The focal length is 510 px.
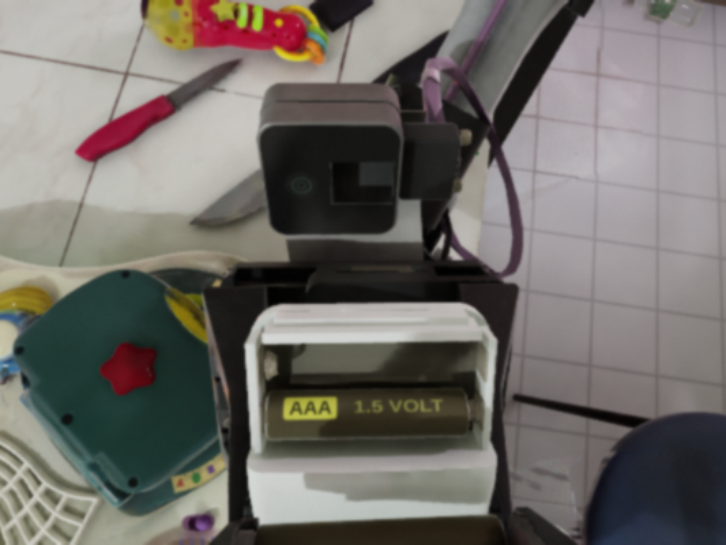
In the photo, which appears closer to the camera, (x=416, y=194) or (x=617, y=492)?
(x=416, y=194)

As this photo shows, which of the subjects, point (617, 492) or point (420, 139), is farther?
point (617, 492)

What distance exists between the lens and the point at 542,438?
152.6 centimetres

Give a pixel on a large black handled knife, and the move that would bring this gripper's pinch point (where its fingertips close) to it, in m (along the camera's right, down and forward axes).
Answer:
(252, 195), offset (-0.104, -0.119, 0.377)

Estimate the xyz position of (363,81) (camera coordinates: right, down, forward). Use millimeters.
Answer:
(0, -191, 511)

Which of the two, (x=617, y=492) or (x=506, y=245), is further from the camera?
(x=506, y=245)

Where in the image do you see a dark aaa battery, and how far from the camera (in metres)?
(387, 420), 0.107 metres

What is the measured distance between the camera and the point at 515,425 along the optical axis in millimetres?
1533

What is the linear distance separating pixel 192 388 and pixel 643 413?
5.269 feet

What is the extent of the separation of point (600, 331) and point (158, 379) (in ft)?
5.150

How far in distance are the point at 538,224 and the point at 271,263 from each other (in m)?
1.627

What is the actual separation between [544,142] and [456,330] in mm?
1830

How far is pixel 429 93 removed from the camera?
7.29 inches

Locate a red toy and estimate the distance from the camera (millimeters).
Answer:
(237, 21), 473 millimeters

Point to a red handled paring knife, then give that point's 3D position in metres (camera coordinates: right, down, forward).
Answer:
[111, 139], at (-0.231, -0.122, 0.476)

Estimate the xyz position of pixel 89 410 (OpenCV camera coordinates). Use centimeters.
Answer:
(-15.6, 7.9, 29.5)

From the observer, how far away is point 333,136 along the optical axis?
5.58 inches

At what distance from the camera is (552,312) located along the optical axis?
162.0 cm

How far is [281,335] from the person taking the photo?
0.104 m

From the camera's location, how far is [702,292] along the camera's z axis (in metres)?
1.648

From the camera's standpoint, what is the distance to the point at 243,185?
1.544 feet
